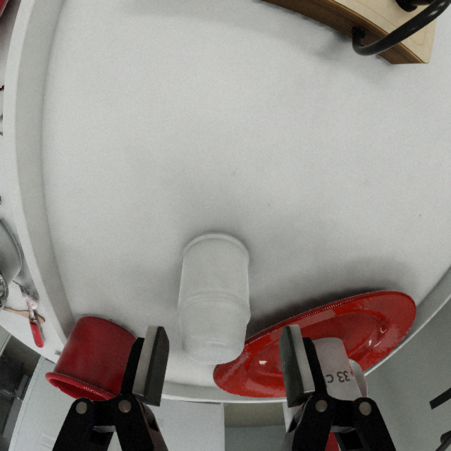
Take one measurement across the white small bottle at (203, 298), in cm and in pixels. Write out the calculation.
True size: about 3.6 cm
Opposite edges: (178, 298), (249, 298)
Size in pixels = 249 - 178 = 71 px
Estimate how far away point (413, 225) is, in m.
0.145
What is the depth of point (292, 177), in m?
0.124
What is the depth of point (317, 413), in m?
0.059
